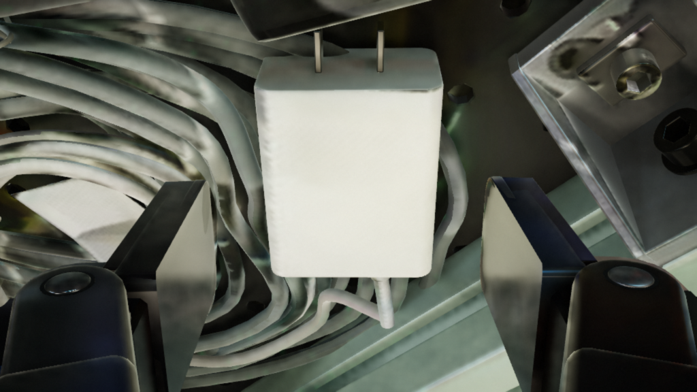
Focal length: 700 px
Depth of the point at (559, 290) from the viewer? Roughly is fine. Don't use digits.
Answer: nine centimetres
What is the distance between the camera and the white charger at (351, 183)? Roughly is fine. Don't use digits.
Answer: fifteen centimetres
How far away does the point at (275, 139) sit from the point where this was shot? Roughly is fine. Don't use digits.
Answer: fourteen centimetres
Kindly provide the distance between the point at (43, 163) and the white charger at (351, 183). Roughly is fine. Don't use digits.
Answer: seven centimetres
